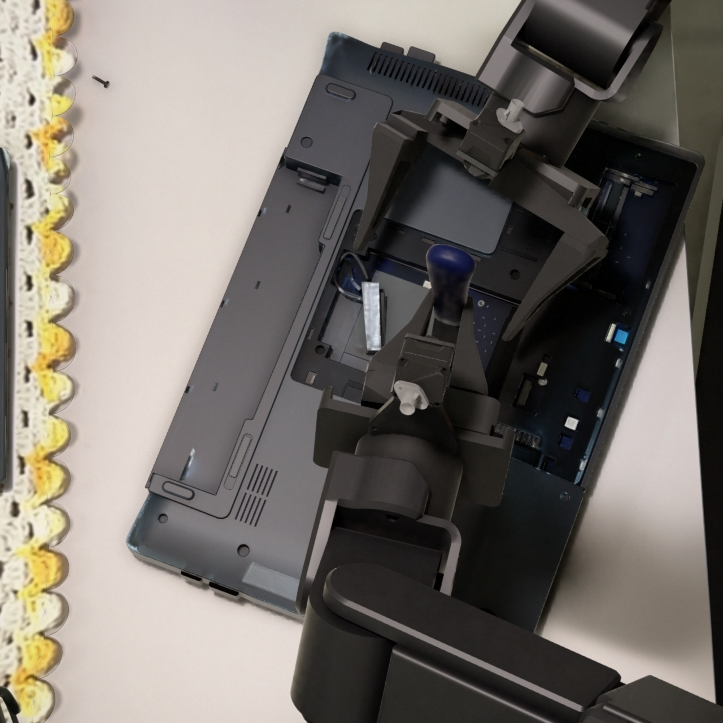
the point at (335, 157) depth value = 1.72 m.
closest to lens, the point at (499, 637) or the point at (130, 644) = The point at (499, 637).
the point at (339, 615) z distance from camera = 1.36 m.
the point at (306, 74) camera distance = 1.77 m.
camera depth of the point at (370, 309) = 1.69 m.
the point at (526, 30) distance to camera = 1.62 m.
